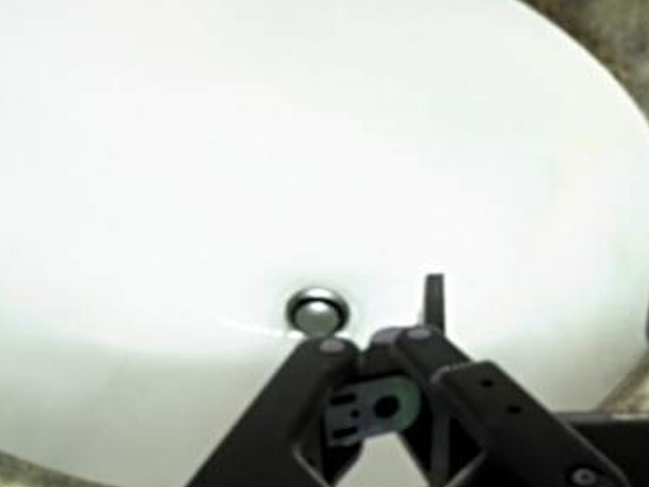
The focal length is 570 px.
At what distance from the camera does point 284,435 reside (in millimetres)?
93

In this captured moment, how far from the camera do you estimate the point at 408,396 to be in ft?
0.39

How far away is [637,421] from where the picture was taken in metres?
0.09

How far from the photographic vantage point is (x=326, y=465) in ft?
0.39
